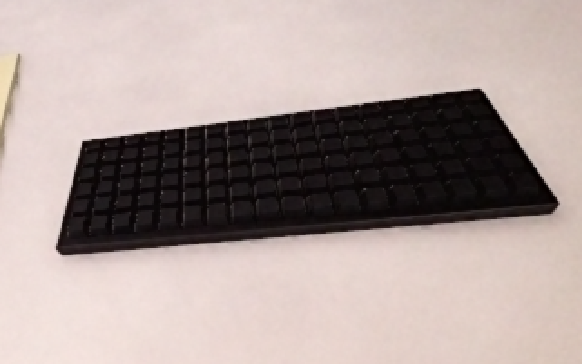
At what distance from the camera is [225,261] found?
30.0 cm

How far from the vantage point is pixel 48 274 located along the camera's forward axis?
28.2 centimetres

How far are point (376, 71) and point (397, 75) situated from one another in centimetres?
2.0

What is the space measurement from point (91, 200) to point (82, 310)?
0.322 feet

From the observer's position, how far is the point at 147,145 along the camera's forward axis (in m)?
0.36

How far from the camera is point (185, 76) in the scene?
18.15 inches

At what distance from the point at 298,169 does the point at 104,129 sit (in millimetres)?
209

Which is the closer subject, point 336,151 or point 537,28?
point 336,151

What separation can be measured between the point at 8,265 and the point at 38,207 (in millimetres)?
63

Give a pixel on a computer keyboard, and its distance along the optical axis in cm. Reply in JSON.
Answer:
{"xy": [274, 162], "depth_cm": 35.1}

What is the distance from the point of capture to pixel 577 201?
348mm

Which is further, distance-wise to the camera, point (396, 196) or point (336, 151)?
point (336, 151)

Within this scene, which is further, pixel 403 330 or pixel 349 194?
pixel 349 194

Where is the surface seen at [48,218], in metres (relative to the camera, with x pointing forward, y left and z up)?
(0.320, 0.215, -0.030)

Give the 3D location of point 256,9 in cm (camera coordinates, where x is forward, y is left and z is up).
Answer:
(55.4, 5.3, 21.5)

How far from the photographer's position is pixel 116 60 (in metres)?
0.49

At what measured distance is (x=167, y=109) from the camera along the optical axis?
16.63 inches

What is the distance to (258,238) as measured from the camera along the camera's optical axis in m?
0.31
